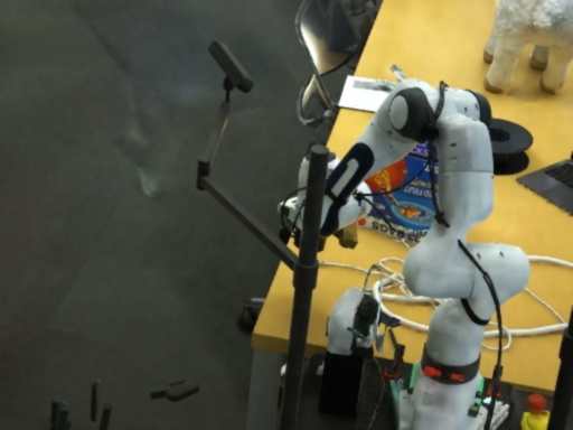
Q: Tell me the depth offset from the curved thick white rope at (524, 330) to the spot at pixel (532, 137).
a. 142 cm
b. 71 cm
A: b.
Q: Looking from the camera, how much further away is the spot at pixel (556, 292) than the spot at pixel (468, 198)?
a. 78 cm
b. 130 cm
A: a.
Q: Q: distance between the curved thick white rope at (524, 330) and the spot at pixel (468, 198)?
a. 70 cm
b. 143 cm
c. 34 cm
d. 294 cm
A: a.
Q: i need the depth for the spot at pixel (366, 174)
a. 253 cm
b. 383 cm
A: b.
